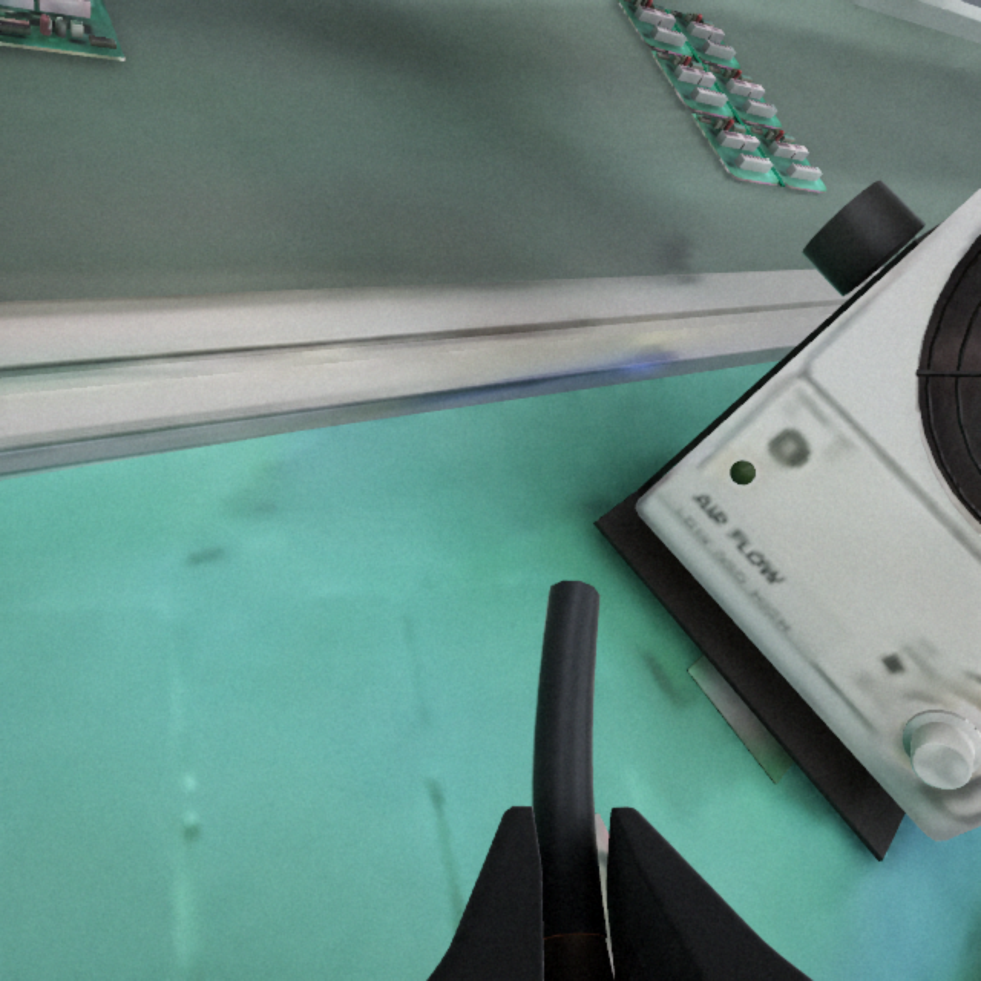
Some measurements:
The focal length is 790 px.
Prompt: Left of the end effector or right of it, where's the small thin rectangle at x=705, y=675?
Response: right

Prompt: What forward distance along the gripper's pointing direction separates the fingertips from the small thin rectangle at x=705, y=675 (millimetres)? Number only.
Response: 172

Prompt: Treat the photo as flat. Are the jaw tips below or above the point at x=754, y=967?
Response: above

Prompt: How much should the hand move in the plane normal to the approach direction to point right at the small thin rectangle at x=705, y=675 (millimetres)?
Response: right: 69, down: 83

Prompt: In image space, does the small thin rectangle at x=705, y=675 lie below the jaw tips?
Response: no

